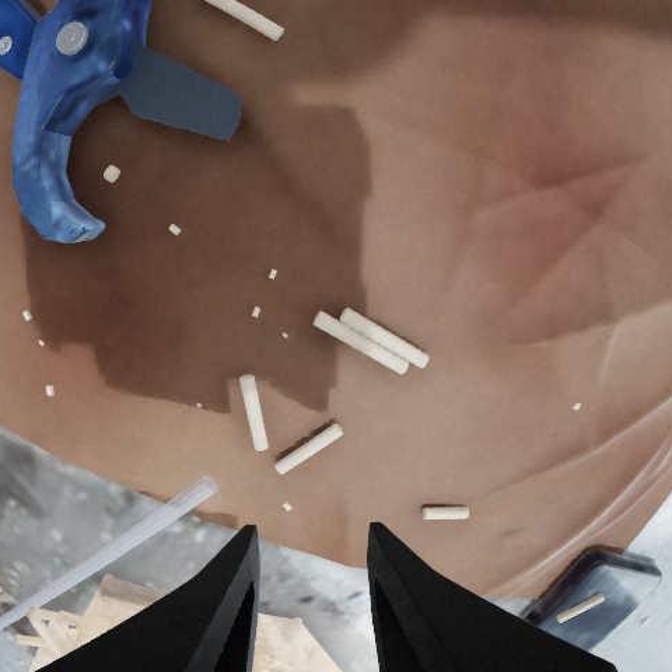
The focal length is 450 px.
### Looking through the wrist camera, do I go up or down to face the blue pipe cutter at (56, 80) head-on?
In the picture, up.

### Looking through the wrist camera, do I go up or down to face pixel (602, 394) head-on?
In the picture, up.

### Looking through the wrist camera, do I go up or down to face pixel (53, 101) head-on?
In the picture, up.

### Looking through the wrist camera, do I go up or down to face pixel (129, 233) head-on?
In the picture, up.

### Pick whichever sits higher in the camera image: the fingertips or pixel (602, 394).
In the camera image, pixel (602, 394) appears higher than the fingertips.

